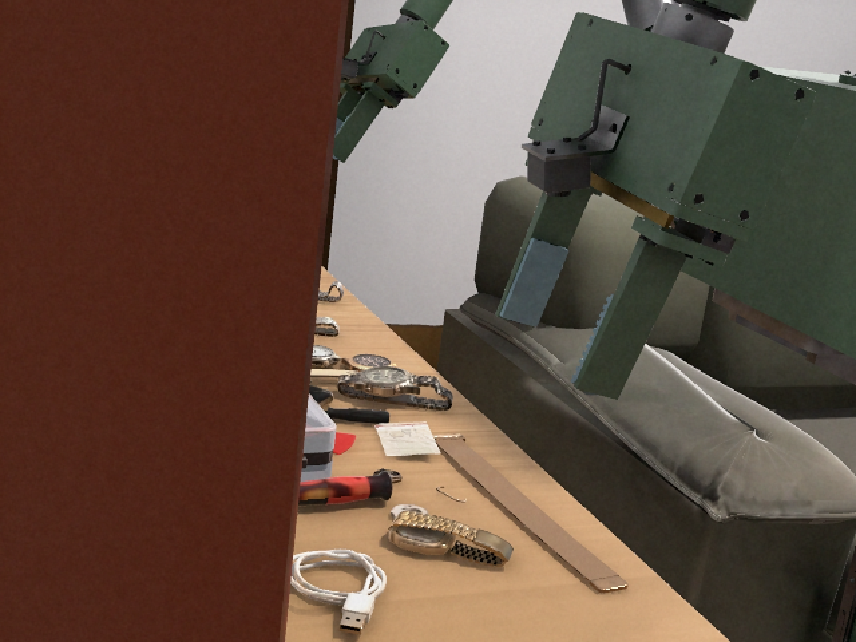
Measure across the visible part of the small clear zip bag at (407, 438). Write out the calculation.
Physical span ≈ 4.0 cm
Edges: (379, 439), (433, 438)
Apparent span = √((433 - 379)² + (439 - 438)²) = 54 px
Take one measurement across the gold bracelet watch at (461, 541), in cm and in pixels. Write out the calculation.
Physical span ≈ 7.7 cm
Edges: (390, 526), (511, 553)
Apparent span = √((511 - 390)² + (553 - 526)²) = 124 px
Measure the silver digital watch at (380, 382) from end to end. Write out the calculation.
Physical span ≈ 9.4 cm
Edges: (338, 377), (451, 393)
Apparent span = √((451 - 338)² + (393 - 377)²) = 114 px
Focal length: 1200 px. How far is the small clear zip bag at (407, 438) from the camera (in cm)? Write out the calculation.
Distance from the camera = focal length × physical span / apparent span = 1200 × 4.0 / 54 = 88.9 cm
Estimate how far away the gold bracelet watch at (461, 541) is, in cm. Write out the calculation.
Distance from the camera = focal length × physical span / apparent span = 1200 × 7.7 / 124 = 74.5 cm
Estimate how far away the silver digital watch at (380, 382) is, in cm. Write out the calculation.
Distance from the camera = focal length × physical span / apparent span = 1200 × 9.4 / 114 = 98.9 cm
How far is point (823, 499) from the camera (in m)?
1.637
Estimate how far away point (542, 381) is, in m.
2.048
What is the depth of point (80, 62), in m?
0.220
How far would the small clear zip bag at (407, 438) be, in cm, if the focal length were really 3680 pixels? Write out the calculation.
Distance from the camera = focal length × physical span / apparent span = 3680 × 4.0 / 54 = 272.6 cm
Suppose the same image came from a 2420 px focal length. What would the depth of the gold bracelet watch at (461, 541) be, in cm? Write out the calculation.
Distance from the camera = focal length × physical span / apparent span = 2420 × 7.7 / 124 = 150.3 cm
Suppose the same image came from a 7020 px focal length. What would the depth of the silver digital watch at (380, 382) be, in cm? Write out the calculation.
Distance from the camera = focal length × physical span / apparent span = 7020 × 9.4 / 114 = 578.8 cm
